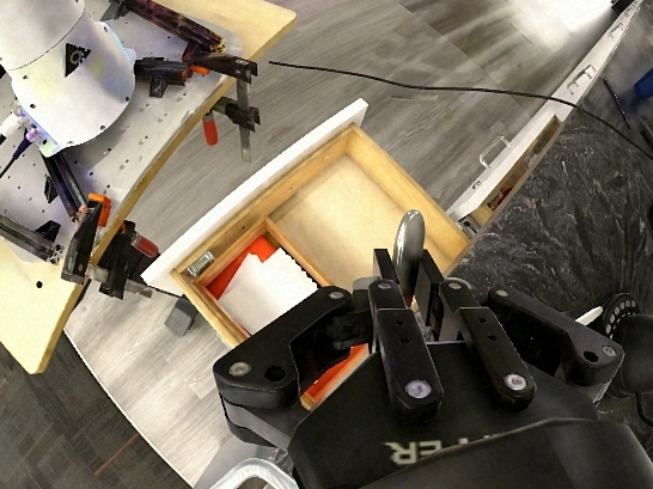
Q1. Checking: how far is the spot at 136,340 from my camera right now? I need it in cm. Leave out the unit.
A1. 112.4

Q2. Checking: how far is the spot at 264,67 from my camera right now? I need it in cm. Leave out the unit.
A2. 148.9

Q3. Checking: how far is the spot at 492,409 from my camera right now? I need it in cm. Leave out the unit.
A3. 6.8

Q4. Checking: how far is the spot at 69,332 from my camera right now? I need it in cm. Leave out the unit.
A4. 108.6

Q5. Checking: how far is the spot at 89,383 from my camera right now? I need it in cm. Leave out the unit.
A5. 104.8

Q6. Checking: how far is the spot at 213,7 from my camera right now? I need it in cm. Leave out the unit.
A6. 46.8

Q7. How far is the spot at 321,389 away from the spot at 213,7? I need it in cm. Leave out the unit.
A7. 66.9

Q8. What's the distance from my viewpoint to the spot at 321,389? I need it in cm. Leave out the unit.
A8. 49.7

